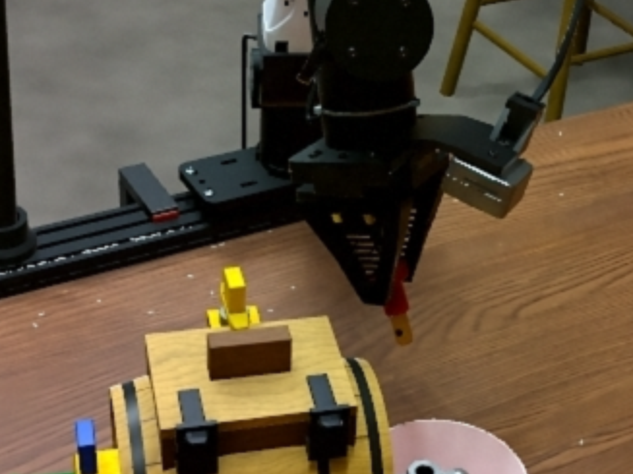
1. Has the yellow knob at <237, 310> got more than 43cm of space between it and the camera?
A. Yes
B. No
A. Yes
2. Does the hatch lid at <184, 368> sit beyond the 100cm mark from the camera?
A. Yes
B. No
B. No
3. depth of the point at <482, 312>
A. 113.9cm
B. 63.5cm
A. 113.9cm
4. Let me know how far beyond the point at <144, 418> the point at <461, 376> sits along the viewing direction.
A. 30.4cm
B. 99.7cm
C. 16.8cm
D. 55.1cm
A. 30.4cm
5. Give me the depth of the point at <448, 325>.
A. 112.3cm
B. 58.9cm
A. 112.3cm
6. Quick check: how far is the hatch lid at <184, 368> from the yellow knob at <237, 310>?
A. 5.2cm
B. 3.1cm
A. 5.2cm
